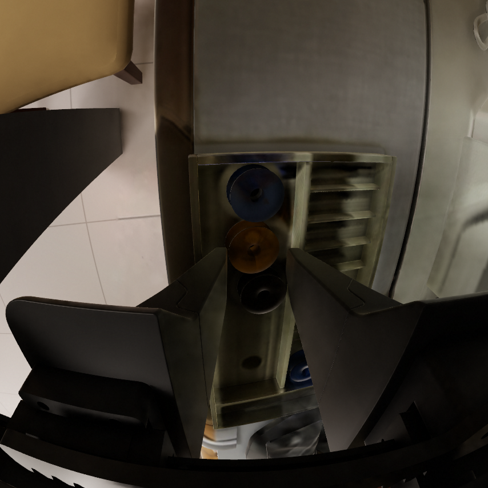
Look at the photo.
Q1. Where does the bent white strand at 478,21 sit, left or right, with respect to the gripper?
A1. right

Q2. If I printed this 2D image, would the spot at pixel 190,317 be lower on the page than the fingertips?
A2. yes

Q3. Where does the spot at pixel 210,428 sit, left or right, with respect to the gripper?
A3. left

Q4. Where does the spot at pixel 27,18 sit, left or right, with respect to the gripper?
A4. left

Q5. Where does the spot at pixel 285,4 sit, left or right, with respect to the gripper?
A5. right

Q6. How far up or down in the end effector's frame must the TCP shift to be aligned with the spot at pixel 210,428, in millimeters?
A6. 158 mm down

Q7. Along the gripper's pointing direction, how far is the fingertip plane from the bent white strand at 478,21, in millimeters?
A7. 38 mm

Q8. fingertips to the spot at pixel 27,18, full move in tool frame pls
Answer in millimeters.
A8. 281 mm to the left, 216 mm up, 237 mm forward

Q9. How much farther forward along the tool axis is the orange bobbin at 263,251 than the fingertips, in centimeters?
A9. 0.7 cm

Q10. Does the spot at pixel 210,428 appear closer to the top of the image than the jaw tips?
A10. no

